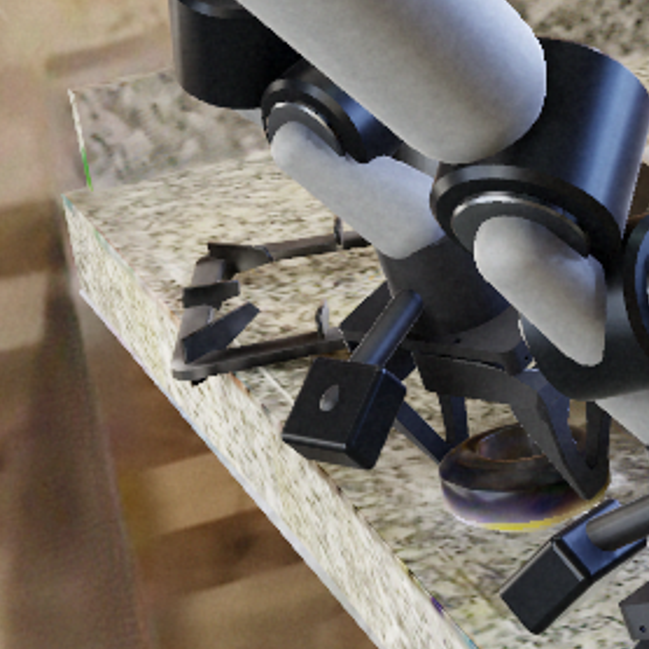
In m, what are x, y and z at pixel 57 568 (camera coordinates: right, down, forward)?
(-0.195, 0.178, 2.180)

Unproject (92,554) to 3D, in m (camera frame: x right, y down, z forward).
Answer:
(-0.170, 0.169, 2.185)

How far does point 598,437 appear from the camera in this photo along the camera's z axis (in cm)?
133.6

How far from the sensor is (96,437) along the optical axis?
2.17m

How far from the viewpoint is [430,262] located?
1287mm

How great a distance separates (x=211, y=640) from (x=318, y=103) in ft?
3.35

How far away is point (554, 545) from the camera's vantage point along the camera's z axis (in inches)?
41.84

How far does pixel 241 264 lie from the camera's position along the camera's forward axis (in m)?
1.82

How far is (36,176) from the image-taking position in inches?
82.86

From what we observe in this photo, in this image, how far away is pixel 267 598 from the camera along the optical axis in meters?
2.23

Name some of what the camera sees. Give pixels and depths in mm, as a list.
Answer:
- dark grey burner grate (199, 328): 1742 mm

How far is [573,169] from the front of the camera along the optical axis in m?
0.94
